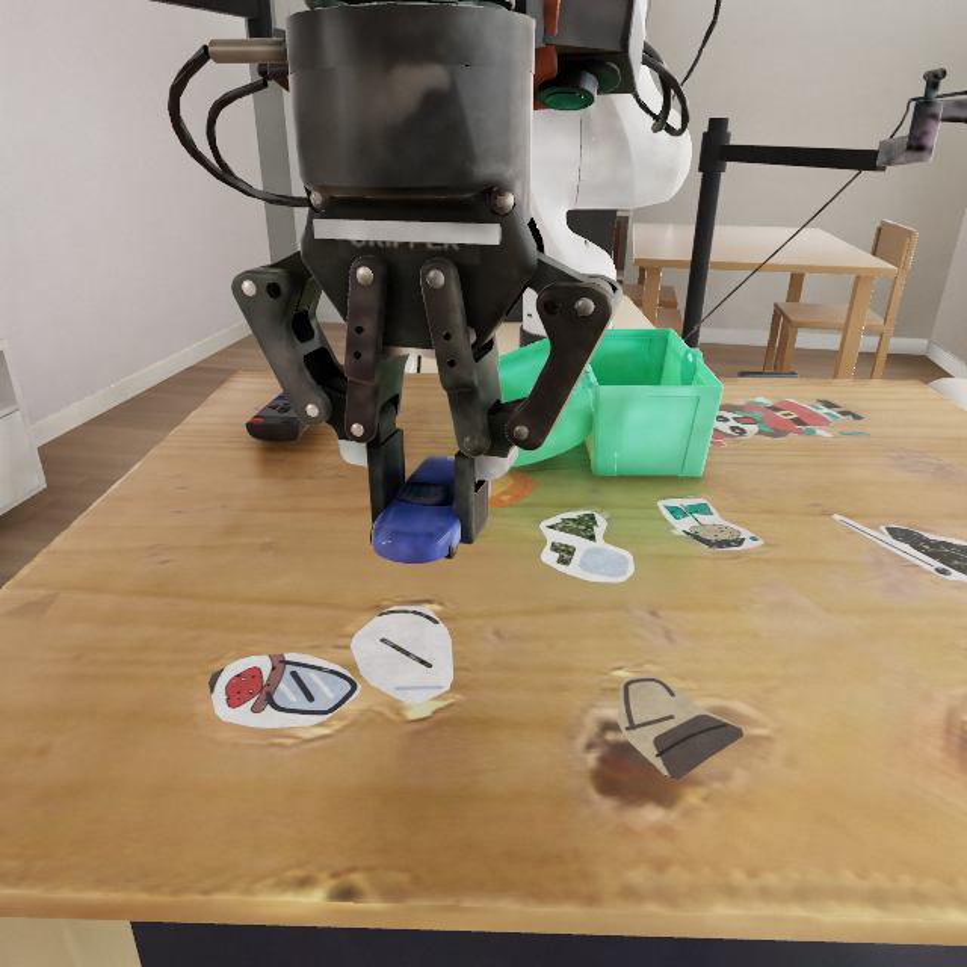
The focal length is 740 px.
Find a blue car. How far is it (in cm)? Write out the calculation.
Pixel: (425, 515)
Endpoints: (383, 509), (454, 509)
Span in the image = 454 - 383 = 71 px
Real span ≈ 2.7 cm
Distance from the camera = focal length × real span / span in the image = 740 × 2.7 / 71 = 28.1 cm
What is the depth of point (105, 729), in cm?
27.1
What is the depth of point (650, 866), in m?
0.222
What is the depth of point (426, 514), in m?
0.275
